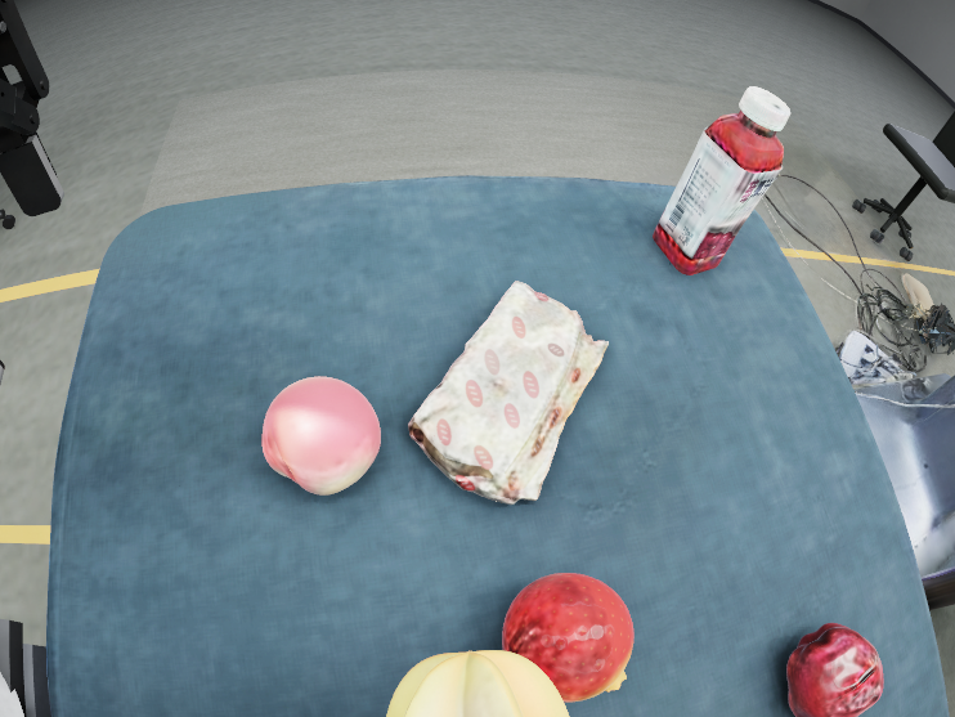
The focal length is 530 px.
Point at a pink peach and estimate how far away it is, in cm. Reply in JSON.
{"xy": [322, 415], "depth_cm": 28.3}
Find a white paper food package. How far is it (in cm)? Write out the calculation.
Pixel: (519, 411)
Edge pixels: (453, 364), (564, 424)
Apparent size = sqrt((564 - 453)^2 + (424 - 364)^2) = 126 px
Physical size ≈ 8.7 cm
Distance = focal length * physical size / apparent size = 530 * 8.7 / 126 = 36.6 cm
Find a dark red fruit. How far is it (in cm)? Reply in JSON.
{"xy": [837, 659], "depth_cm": 24.8}
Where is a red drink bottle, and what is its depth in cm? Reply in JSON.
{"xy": [725, 196], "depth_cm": 37.7}
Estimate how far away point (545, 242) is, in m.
0.459
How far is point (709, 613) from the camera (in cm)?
31.8
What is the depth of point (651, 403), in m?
0.392
